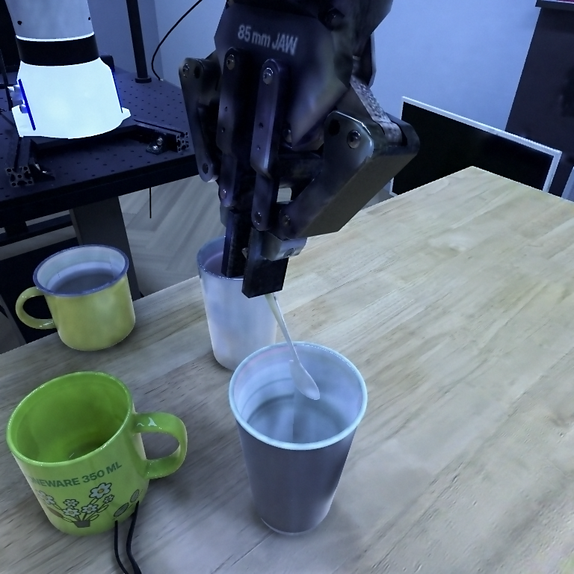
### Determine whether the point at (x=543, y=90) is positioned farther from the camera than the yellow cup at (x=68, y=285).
Yes.

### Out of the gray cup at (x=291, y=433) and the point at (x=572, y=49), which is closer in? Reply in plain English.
The closer one is the gray cup at (x=291, y=433).

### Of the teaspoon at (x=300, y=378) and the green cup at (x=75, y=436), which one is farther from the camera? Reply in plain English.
The green cup sits farther back.

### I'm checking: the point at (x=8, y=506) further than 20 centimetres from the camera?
Yes.

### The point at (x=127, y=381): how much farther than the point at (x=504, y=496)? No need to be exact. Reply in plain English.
9 centimetres more distance.

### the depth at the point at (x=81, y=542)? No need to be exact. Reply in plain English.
Maybe 36 centimetres.

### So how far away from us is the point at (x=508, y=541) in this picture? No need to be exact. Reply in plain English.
Close to 37 centimetres.

